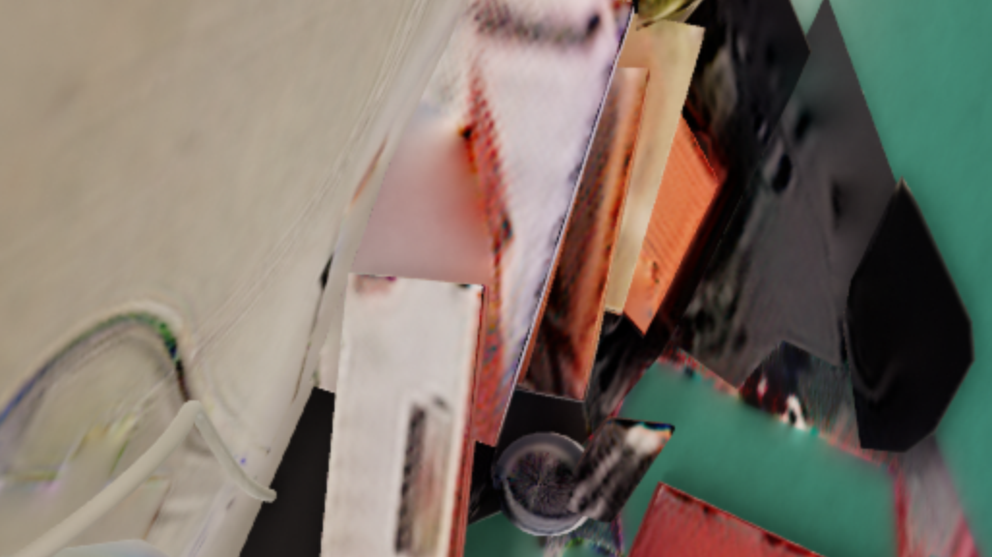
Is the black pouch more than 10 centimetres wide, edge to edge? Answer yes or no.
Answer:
no
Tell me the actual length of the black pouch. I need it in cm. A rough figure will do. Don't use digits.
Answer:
fifteen centimetres
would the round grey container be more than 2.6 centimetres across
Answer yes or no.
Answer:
yes
